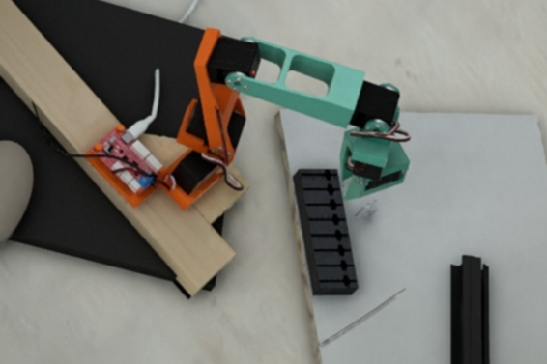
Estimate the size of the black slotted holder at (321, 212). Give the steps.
Actual size ≈ 11.9 cm
Edges: (314, 168), (336, 295)
Size in the image = √((336 − 314)² + (295 − 168)²) = 129 px
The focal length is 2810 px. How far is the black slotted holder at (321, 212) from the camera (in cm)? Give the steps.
Distance from the camera = focal length × actual size / size in the image = 2810 × 11.9 / 129 = 259.2 cm
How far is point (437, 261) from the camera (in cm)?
254.9
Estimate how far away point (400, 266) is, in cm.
253.2
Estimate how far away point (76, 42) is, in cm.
249.9
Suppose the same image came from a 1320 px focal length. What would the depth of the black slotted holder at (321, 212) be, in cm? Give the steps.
Distance from the camera = focal length × actual size / size in the image = 1320 × 11.9 / 129 = 121.8 cm
